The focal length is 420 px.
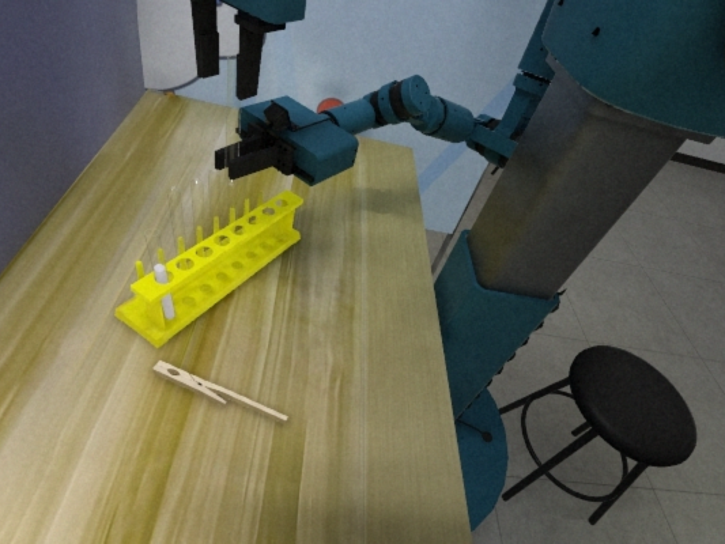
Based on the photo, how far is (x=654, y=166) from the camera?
46.9 centimetres

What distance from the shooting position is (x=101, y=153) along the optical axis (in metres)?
0.791

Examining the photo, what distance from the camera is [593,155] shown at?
460mm

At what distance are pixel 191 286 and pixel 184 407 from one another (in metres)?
0.178

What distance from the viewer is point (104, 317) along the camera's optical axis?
0.562 m

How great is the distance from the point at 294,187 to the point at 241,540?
617 mm

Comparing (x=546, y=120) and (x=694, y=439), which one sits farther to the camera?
(x=694, y=439)

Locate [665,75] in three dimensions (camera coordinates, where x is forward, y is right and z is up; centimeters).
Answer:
(34.9, 25.5, 16.5)

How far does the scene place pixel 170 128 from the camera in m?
0.897

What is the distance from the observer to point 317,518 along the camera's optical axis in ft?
1.495

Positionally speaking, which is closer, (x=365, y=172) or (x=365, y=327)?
(x=365, y=327)

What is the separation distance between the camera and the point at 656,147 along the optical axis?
1.485ft

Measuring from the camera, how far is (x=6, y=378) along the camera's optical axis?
0.483 m

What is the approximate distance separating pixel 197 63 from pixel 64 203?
16.61 inches

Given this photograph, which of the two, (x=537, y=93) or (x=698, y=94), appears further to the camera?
(x=537, y=93)

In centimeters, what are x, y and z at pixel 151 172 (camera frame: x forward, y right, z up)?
(78.6, -38.9, 18.5)

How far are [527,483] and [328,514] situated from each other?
954 millimetres
